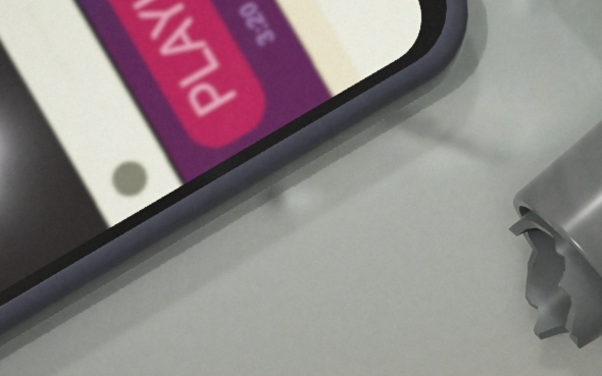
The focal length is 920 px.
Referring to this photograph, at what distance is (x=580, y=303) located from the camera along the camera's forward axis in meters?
0.121

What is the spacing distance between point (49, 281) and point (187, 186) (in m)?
0.024

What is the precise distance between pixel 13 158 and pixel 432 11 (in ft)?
0.215

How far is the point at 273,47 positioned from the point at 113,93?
0.025 meters

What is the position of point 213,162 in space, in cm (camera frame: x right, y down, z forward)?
(-1.3, -0.4, 13.7)

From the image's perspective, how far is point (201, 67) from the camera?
0.452 feet

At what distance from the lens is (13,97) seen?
0.139 meters

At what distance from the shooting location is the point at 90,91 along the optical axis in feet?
0.454

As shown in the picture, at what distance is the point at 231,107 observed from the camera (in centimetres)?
13.7

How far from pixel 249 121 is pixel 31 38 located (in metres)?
0.035

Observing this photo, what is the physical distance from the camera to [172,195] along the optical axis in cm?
13.7

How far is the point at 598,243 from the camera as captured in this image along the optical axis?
11.8cm

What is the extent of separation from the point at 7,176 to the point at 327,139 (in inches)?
1.85

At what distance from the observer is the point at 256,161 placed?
13.7 cm

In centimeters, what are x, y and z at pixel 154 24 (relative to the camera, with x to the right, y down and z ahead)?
(-2.2, -2.4, 13.8)

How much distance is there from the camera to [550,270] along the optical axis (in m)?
0.140

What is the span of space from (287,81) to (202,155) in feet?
0.055

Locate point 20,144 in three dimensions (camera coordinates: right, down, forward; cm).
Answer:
(-4.1, -0.6, 13.9)
